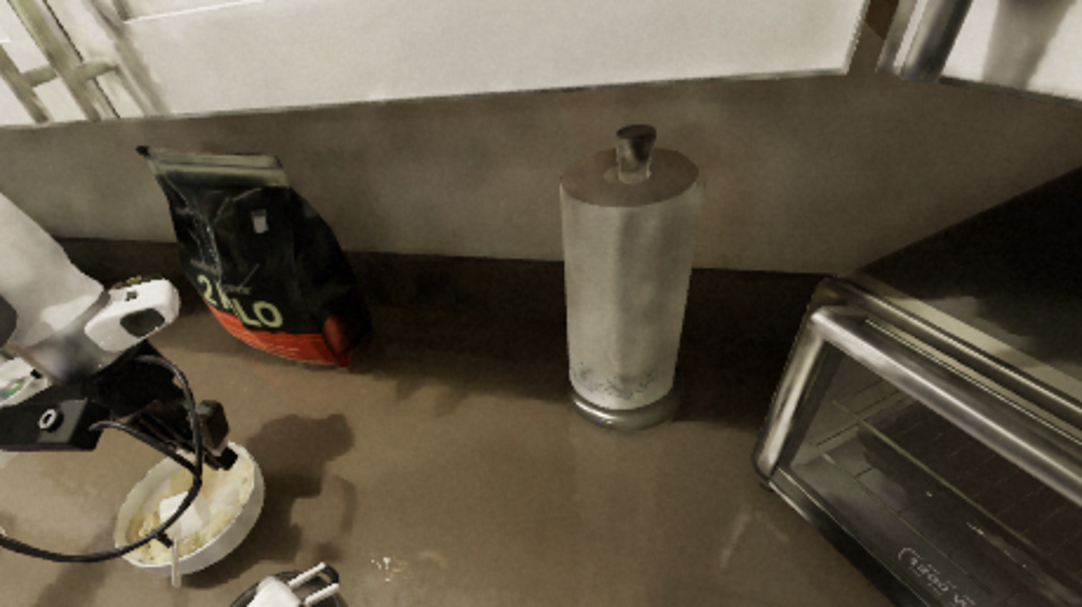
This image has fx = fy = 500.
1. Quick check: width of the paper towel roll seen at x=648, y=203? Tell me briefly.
Probably around 0.123 metres.
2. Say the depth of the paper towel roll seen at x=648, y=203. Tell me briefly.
0.430 metres from the camera.
